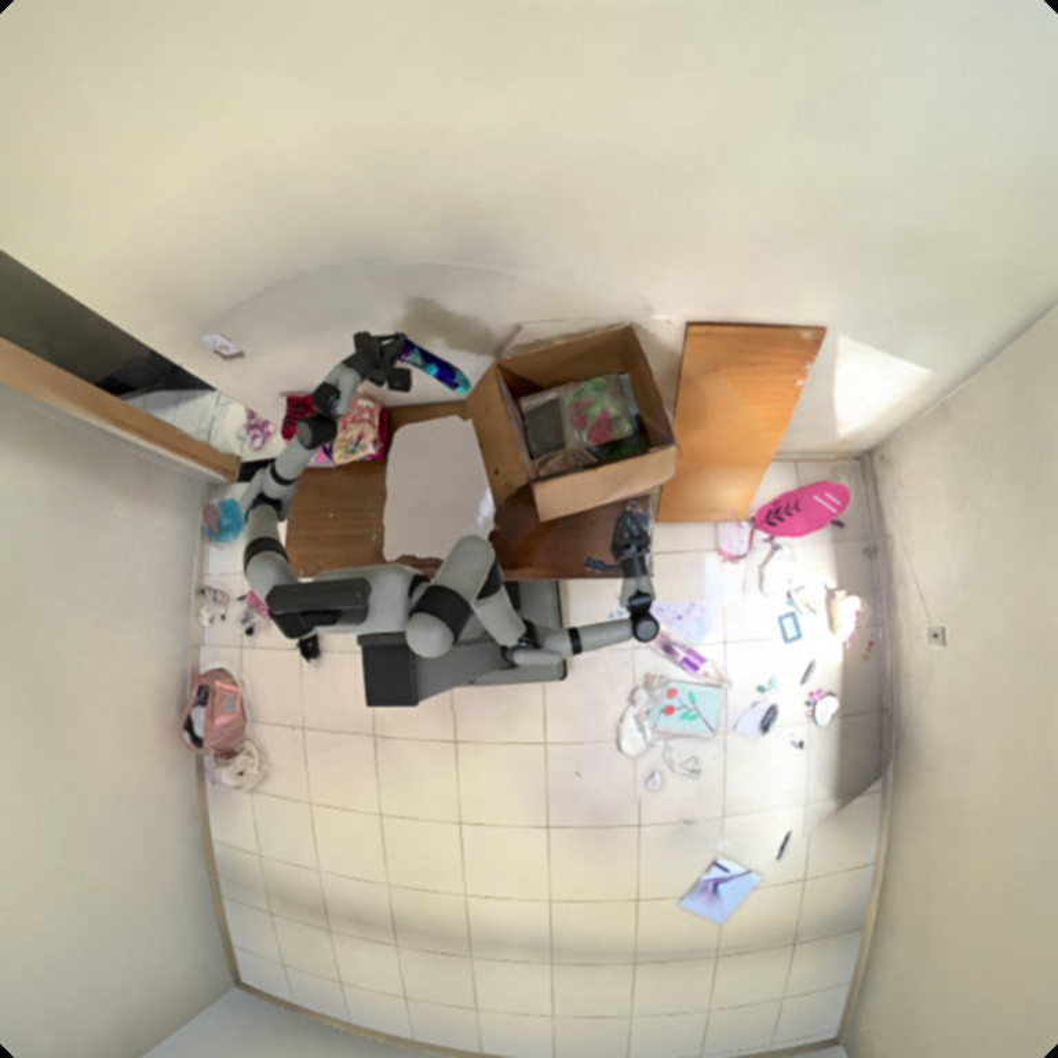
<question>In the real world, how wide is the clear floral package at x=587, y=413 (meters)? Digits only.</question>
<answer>0.17</answer>
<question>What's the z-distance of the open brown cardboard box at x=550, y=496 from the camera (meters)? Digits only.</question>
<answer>1.12</answer>
